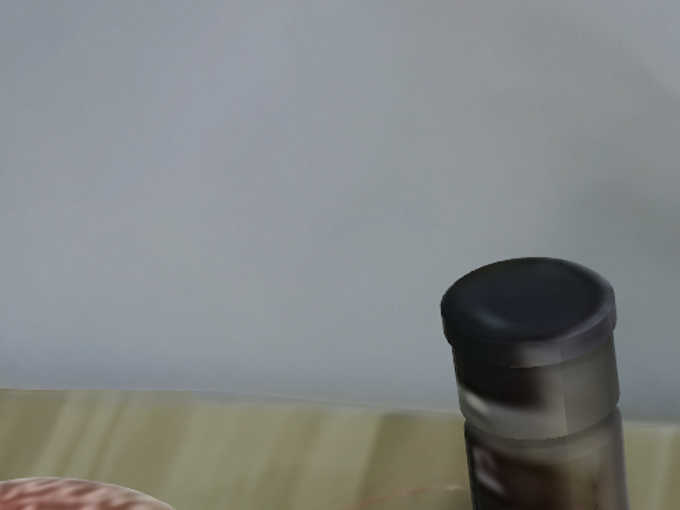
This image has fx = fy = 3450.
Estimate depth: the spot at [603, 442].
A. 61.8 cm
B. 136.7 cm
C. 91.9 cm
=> C
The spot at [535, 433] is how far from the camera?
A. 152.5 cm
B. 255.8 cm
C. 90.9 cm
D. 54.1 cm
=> C
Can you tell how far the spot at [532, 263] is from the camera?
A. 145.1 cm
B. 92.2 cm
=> B
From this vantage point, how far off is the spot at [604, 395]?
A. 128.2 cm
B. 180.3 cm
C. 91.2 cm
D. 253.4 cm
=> C
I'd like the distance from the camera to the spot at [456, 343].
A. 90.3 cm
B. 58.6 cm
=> A
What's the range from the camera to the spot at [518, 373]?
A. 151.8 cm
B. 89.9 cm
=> B
